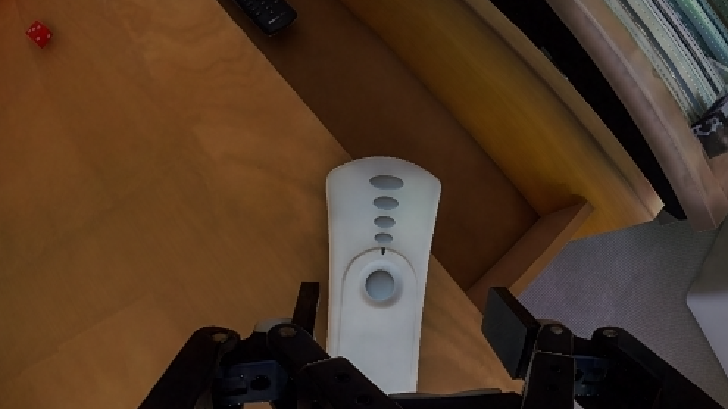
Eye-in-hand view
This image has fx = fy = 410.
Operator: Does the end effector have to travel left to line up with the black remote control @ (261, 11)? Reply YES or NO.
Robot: YES.
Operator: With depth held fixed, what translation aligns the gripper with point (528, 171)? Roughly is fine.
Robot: 0.18 m right, 0.02 m up.
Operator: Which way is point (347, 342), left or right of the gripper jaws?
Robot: Left.
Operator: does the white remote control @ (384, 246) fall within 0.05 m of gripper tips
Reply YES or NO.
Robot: YES.
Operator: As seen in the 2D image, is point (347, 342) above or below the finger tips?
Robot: Below.
